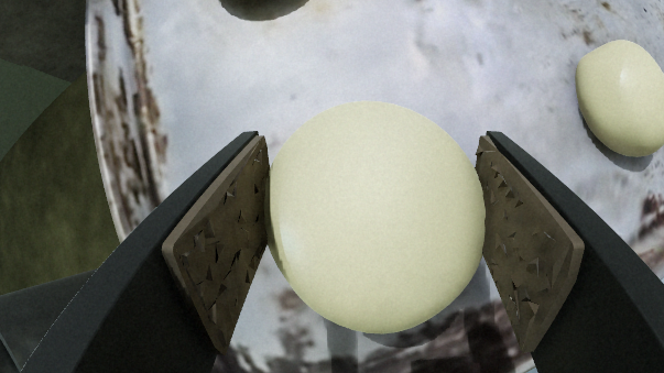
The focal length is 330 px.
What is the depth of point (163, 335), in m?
0.034
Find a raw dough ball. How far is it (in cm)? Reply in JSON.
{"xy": [373, 260], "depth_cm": 6.1}
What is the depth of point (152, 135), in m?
0.135
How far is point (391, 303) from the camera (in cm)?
6.5
